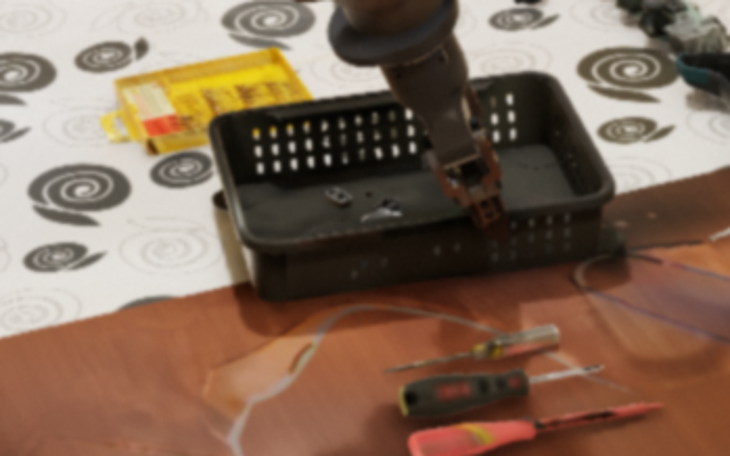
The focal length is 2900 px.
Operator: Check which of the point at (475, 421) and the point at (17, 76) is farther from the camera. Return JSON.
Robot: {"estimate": "point at (17, 76)"}
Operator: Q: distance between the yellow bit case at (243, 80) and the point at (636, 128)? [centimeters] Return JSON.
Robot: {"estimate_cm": 30}
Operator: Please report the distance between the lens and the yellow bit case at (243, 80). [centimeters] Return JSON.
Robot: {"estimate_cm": 215}
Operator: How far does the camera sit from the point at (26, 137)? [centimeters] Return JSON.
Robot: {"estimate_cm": 210}
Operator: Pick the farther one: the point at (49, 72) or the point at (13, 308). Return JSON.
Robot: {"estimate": "point at (49, 72)"}
